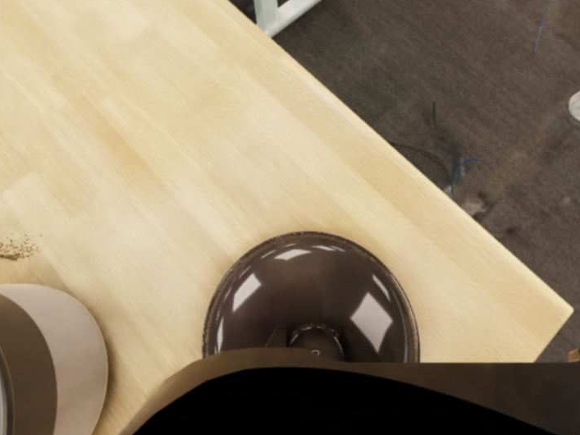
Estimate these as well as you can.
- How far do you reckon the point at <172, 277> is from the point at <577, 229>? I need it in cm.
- around 134.8cm
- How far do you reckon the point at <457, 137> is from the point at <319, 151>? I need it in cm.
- around 104.6cm
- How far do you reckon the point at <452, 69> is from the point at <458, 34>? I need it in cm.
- around 19.4cm
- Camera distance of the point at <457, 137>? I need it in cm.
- around 94.8cm
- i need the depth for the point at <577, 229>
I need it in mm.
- around 884mm
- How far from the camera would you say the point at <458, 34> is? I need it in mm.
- around 1040mm
